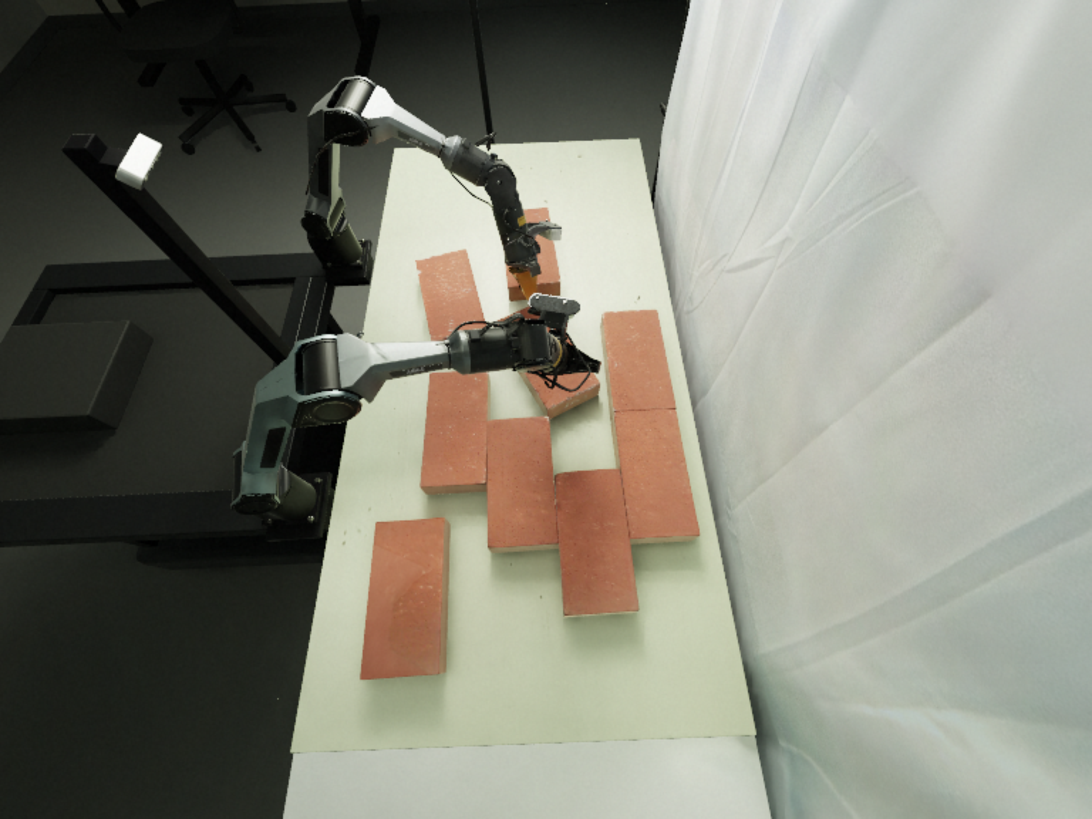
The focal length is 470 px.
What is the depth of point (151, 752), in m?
1.322
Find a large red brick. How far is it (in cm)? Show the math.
Pixel: (457, 407)
Edge pixels: (425, 432), (486, 434)
Apparent span = sqrt((486 - 425)^2 + (434 - 432)^2) = 61 px
Actual span: about 11.5 cm
Distance from the camera = focal length * actual span / apparent span = 470 * 11.5 / 61 = 88.6 cm
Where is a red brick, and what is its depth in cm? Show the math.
Pixel: (641, 336)
Edge pixels: (604, 367), (666, 357)
Apparent span = sqrt((666 - 604)^2 + (367 - 357)^2) = 63 px
Actual span: about 12.6 cm
Distance from the camera = focal length * actual span / apparent span = 470 * 12.6 / 63 = 94.0 cm
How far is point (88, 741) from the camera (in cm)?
133.7
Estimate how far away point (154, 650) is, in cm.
143.9
